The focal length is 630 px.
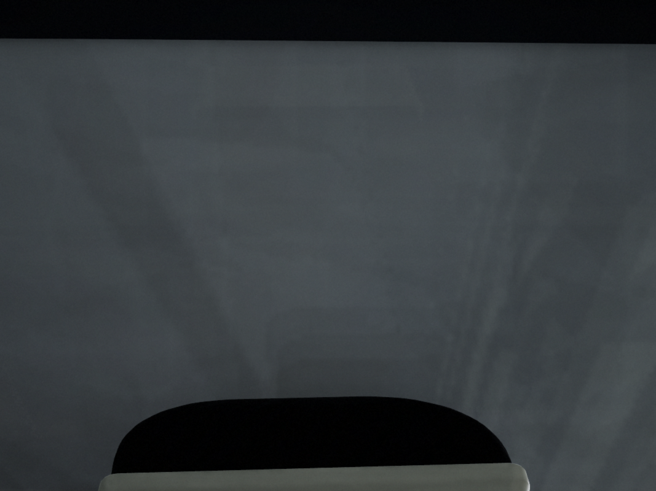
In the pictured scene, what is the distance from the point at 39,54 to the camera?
0.278 feet

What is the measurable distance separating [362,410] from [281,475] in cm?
1.5

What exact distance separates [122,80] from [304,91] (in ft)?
0.084

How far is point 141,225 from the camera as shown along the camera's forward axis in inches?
4.16

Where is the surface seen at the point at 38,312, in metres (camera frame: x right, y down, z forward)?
(-0.055, 0.013, 0.120)

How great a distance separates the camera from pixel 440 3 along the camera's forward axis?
81mm

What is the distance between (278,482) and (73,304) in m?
0.063

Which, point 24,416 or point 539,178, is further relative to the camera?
point 24,416

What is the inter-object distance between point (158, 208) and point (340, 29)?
42 millimetres

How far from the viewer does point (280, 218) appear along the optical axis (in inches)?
4.16

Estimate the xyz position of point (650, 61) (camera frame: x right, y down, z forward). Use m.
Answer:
(0.045, -0.026, 0.088)

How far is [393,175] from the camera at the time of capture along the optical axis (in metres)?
0.100

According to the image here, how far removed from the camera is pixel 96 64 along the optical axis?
86mm

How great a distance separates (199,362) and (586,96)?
0.292 feet

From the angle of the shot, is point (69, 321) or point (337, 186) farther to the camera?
point (69, 321)

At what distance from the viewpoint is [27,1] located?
0.260 ft

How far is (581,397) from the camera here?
145mm

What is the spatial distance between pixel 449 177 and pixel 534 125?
15 mm

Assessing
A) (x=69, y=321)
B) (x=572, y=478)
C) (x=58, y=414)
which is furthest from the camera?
(x=572, y=478)

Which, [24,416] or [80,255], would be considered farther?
[24,416]

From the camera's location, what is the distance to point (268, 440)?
80 mm

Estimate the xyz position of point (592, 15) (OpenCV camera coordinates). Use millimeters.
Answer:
(35, -30, 83)

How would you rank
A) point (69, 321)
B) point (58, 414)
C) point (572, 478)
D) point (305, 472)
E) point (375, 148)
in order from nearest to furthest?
point (305, 472)
point (375, 148)
point (69, 321)
point (58, 414)
point (572, 478)
